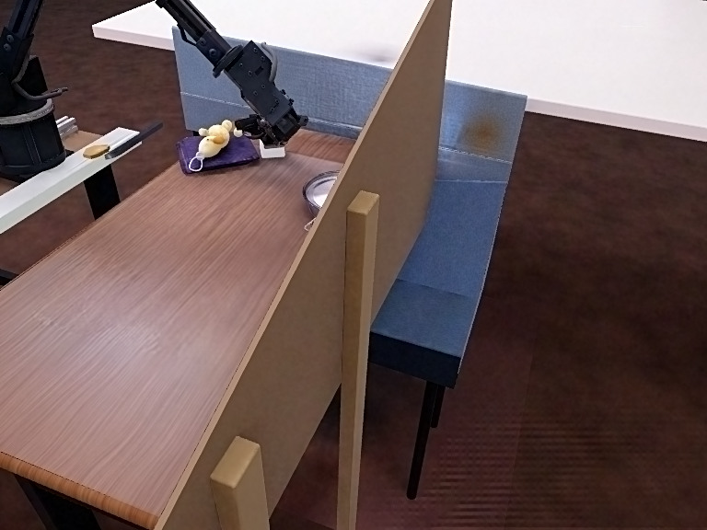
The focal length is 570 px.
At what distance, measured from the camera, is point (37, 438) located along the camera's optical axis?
1.576 ft

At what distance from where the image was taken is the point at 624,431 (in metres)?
1.32

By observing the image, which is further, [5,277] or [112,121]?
[112,121]

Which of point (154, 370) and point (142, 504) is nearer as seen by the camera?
point (142, 504)

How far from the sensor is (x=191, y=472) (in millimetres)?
357

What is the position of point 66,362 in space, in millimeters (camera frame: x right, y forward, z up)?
(-272, 545, -93)

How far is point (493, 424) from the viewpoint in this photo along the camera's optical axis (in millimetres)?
1322

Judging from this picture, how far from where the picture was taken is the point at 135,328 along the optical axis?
22.99 inches

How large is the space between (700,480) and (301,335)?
115.1 centimetres

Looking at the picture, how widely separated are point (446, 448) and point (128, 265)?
86.5cm

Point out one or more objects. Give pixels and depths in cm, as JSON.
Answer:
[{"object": "yellow duck", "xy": [212, 140], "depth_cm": 82.9}]

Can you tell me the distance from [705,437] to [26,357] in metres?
1.39

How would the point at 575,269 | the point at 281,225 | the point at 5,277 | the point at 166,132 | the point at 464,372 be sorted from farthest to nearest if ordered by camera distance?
the point at 166,132 → the point at 575,269 → the point at 464,372 → the point at 5,277 → the point at 281,225

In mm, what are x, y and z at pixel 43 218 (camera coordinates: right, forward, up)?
(-1026, 1901, 154)

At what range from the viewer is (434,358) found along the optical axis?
2.800 ft

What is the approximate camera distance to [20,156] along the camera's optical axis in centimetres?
76.6

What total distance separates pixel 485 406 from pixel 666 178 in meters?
1.45

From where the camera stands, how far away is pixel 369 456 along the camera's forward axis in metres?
1.25
